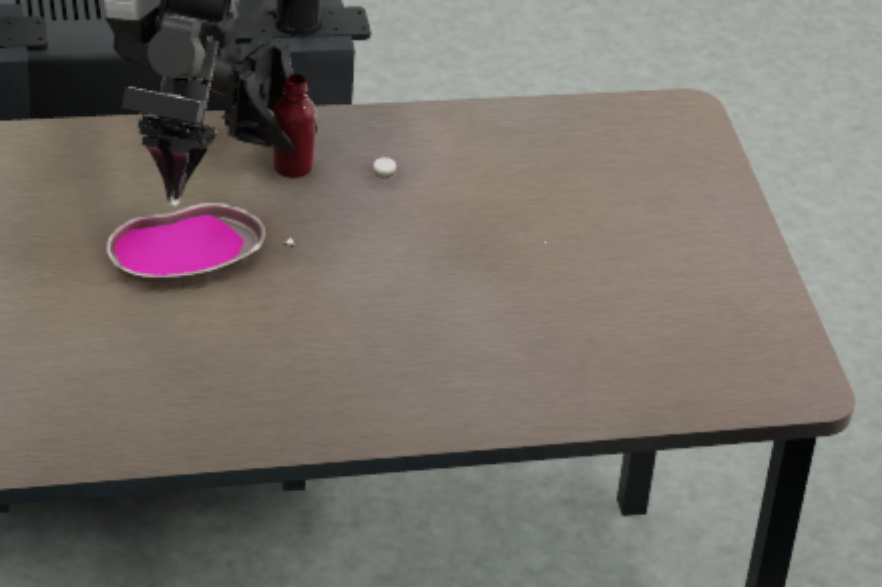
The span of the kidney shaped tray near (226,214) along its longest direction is 0.7ft.
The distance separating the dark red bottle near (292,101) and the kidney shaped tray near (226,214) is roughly 0.5ft.
